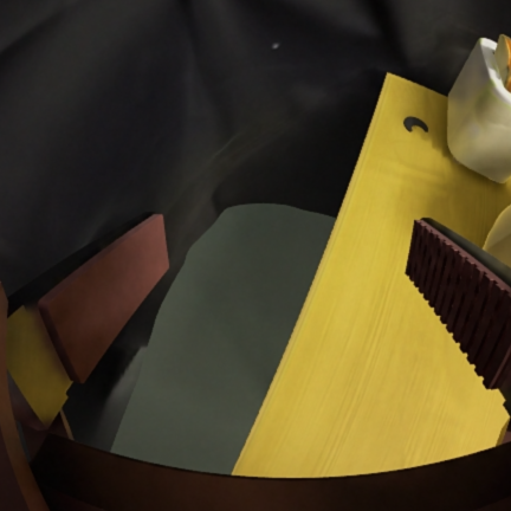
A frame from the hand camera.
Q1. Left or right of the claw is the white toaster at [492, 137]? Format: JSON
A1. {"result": "right"}

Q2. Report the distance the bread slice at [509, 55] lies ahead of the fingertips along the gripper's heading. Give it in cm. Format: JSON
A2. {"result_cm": 24.3}

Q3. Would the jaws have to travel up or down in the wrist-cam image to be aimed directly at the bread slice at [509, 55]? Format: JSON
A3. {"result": "up"}

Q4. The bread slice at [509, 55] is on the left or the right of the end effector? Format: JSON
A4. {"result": "right"}

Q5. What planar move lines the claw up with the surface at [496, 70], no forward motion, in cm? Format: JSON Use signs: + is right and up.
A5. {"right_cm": 30.3, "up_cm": 16.8}

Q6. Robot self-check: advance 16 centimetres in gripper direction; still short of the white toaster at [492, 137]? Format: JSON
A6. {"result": true}

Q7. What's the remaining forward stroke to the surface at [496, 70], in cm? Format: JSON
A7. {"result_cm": 27.5}

